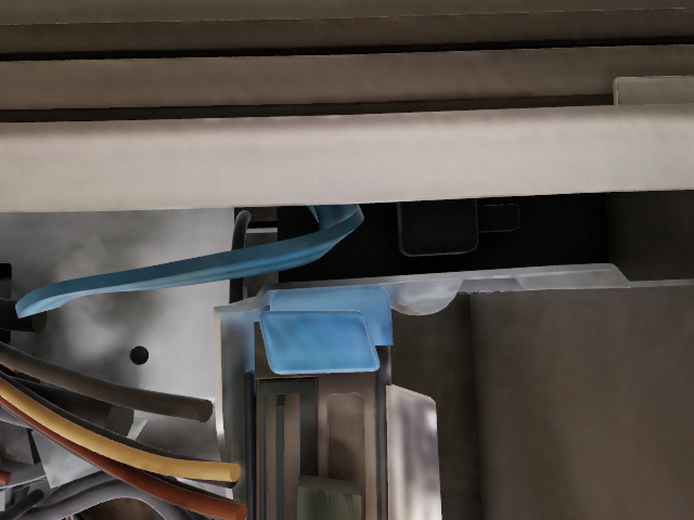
- Range to point (171, 376)? Reply in plain English.
- The depth is 139 millimeters.
- how far between point (685, 445) and point (145, 315)
Reply in plain English.
- Best guess: 110 millimeters.
- depth of point (7, 70)
Reply in plain English.
- About 73 millimeters from the camera.
